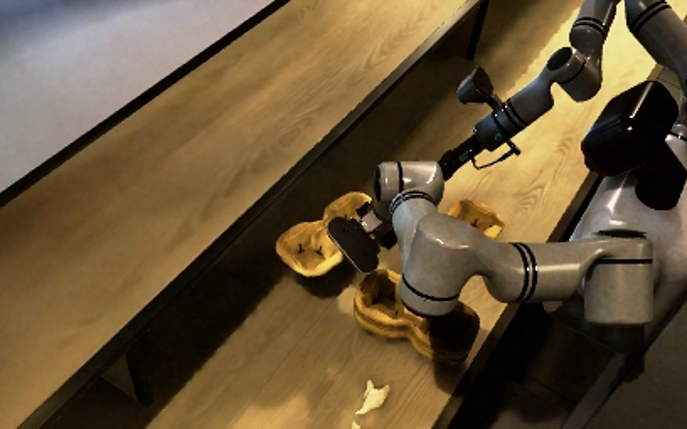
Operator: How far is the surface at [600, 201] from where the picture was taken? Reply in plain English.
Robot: 41.3 inches, roughly.
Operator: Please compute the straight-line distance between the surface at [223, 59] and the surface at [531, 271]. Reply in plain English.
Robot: It comes to 29.7 inches.
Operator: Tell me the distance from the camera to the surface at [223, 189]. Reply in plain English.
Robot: It's roughly 43.8 inches from the lens.
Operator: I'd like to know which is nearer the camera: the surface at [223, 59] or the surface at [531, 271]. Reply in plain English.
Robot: The surface at [531, 271] is closer to the camera.
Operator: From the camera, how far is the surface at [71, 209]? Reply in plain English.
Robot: Close to 41.6 inches.
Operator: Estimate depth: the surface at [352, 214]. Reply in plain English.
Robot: Looks like 53.1 inches.
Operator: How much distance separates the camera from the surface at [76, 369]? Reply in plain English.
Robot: Somewhere near 35.2 inches.
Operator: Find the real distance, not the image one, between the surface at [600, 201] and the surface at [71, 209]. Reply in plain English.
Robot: Estimated: 30.3 inches.
